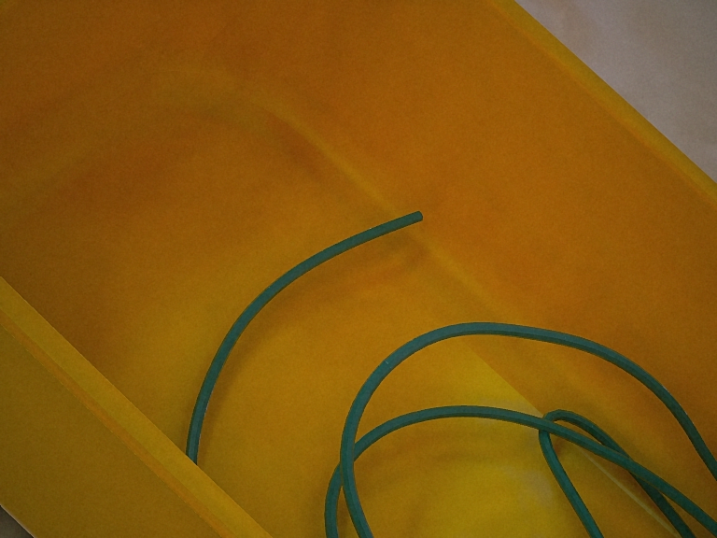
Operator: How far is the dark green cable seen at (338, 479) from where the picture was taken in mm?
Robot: approx. 431 millimeters
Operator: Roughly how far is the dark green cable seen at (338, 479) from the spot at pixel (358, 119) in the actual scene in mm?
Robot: approx. 97 millimeters
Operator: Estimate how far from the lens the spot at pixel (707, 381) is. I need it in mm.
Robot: approx. 470 millimeters
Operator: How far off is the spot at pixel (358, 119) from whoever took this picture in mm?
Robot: approx. 486 millimeters
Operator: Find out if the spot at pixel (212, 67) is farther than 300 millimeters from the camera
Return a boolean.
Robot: true
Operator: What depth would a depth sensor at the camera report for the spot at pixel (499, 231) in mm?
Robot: approx. 480 millimeters
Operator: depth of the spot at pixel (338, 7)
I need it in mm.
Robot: approx. 472 millimeters
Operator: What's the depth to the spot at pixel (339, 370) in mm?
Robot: approx. 459 millimeters
